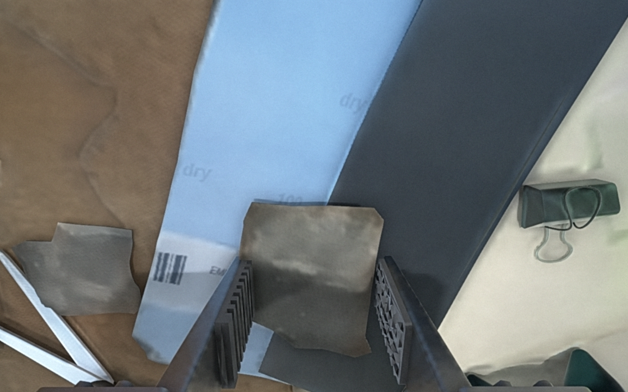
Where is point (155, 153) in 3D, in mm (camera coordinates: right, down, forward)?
(-68, -18, 134)

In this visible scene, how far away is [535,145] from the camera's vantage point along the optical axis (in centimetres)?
13.2

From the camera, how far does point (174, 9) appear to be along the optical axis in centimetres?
11.8

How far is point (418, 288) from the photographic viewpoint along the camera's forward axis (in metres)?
0.151

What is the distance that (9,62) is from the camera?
123mm

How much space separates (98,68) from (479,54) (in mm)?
149

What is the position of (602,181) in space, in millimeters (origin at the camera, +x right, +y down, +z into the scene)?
(124, -6, 134)

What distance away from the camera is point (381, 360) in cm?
16.2

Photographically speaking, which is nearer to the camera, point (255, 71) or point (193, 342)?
point (193, 342)

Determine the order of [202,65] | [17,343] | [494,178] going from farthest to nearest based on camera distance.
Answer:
[17,343] → [494,178] → [202,65]

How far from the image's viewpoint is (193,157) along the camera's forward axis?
126 millimetres

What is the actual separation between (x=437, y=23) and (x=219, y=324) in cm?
12.6

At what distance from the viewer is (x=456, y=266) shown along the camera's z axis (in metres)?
0.149

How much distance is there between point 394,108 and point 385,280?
6.7 cm

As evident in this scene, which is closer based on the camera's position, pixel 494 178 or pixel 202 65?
pixel 202 65

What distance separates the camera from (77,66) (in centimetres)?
12.4

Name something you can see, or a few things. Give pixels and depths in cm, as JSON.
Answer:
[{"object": "black-handled scissors", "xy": [68, 337], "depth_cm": 16.0}, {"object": "worn grey sandpaper scrap", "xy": [324, 302], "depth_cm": 12.6}, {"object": "dark green binder clip", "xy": [579, 204], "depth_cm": 13.0}]

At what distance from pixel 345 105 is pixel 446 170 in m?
0.051
